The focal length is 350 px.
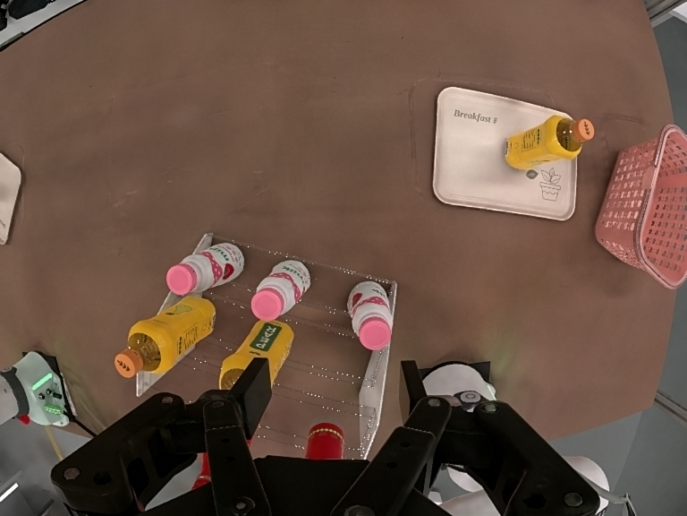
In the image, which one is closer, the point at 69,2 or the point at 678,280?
the point at 678,280

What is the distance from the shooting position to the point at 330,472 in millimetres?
78

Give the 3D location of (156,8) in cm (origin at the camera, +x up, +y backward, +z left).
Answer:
(55.9, -55.3, 42.1)

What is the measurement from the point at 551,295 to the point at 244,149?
2.168 ft

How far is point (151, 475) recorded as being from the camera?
8.5 cm

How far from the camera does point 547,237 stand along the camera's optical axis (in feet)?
1.959

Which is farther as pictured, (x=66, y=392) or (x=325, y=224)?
(x=66, y=392)

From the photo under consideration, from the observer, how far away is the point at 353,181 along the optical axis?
59.4 cm

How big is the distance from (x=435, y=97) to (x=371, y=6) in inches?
8.96

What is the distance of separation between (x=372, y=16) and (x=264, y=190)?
400mm

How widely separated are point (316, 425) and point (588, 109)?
79.1cm

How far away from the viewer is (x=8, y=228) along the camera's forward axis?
0.607 meters

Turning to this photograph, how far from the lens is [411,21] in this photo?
0.553 metres

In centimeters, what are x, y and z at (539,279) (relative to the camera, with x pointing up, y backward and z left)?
(-4.2, -60.7, -38.8)

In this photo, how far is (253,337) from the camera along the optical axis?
443mm

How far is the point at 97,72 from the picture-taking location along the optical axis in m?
0.572

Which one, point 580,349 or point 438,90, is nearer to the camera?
point 438,90
